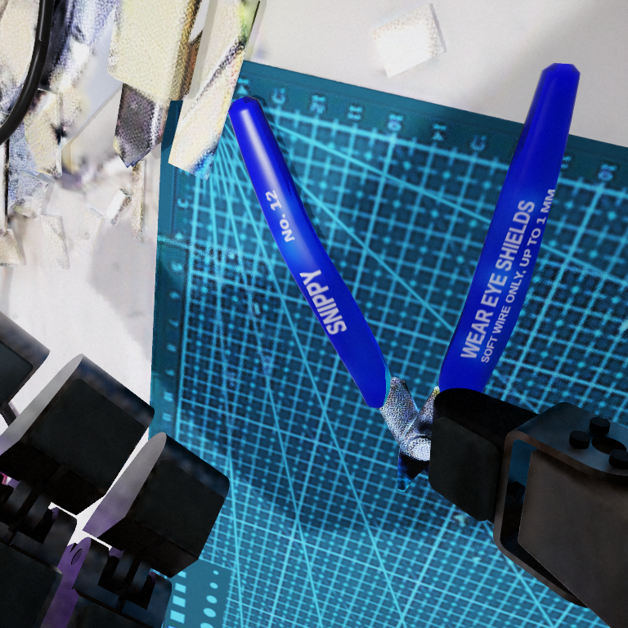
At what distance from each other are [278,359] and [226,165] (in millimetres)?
62

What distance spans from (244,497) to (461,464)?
0.334 feet

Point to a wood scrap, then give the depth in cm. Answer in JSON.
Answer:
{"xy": [136, 177], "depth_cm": 15.0}

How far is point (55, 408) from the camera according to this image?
0.119m

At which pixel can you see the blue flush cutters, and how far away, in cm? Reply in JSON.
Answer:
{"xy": [343, 313], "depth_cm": 14.6}

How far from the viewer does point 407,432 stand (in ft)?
0.525

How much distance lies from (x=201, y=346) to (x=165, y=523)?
58 mm

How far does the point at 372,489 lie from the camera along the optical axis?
0.592ft

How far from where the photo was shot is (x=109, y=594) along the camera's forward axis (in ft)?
0.408

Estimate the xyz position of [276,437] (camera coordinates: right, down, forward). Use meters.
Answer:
(-0.013, 0.043, 0.181)

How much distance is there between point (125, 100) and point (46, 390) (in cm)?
7.6

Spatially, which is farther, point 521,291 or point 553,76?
point 521,291

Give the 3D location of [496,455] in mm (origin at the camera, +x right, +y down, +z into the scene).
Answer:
(42, 32, 117)

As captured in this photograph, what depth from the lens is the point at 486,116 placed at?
12.2 centimetres

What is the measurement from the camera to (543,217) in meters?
0.122

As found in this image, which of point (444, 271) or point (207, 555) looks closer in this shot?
point (444, 271)

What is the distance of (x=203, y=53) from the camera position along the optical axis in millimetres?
129

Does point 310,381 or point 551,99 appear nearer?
point 551,99

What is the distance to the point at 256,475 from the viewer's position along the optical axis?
191 mm
